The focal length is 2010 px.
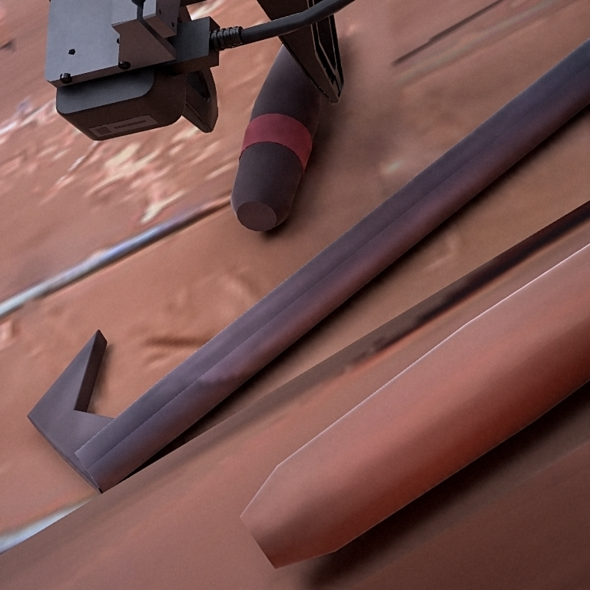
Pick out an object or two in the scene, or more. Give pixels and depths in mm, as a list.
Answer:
- screwdriver handle (292,116): 811 mm
- wooden tool handle (402,436): 495 mm

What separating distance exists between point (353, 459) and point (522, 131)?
0.882 feet

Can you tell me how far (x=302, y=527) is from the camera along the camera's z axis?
49.6 cm

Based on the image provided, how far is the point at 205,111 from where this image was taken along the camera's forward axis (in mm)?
830

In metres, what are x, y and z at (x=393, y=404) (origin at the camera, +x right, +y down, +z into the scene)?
(0.024, 0.027, 0.498)

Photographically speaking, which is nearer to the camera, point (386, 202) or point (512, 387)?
point (512, 387)

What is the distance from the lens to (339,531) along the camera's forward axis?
1.632 ft

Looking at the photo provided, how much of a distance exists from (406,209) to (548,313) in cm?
23.5

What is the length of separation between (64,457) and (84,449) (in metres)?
0.030

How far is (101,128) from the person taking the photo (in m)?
0.729

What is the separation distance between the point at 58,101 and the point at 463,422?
28.1 centimetres

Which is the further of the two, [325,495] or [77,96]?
[77,96]

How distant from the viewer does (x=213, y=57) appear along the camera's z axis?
71.0 cm

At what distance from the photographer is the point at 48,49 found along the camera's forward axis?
72.6 cm

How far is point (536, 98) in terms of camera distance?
73.8 centimetres

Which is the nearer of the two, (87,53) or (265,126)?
(87,53)

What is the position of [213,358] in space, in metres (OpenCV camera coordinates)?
(-0.029, 0.023, 0.716)

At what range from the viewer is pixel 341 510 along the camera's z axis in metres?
0.495
